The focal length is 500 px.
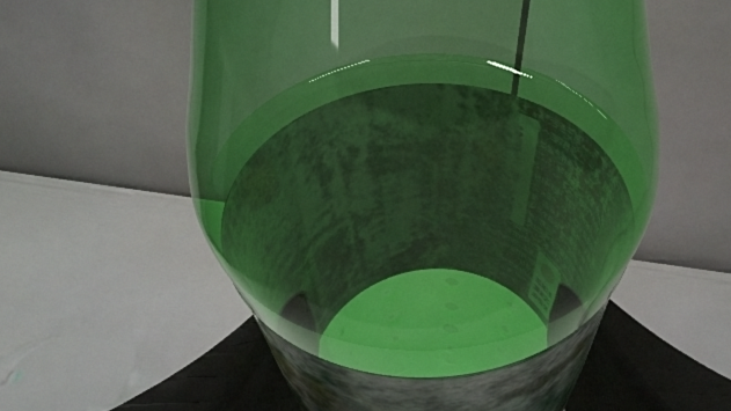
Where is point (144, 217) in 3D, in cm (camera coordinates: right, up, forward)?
(-13.8, -1.0, 35.1)

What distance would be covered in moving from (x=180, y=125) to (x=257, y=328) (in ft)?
0.835

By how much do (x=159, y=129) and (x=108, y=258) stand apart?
0.084 meters

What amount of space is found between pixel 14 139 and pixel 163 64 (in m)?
0.157

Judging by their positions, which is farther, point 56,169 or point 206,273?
point 56,169

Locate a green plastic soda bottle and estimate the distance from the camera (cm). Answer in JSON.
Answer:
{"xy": [481, 103], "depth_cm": 3.8}

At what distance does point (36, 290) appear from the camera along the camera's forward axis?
0.314 m

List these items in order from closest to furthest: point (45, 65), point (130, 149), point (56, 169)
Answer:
point (45, 65), point (130, 149), point (56, 169)

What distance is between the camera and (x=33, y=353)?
11.09 inches

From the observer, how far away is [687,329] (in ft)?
0.773

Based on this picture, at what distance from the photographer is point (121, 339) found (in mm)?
281

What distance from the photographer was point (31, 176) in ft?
1.300

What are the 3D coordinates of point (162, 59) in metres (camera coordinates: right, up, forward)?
(-0.104, 0.076, 0.295)

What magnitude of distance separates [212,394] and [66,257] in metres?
0.296

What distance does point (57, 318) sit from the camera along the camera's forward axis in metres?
0.297

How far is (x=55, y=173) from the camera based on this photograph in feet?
1.311

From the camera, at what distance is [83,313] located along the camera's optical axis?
0.976ft
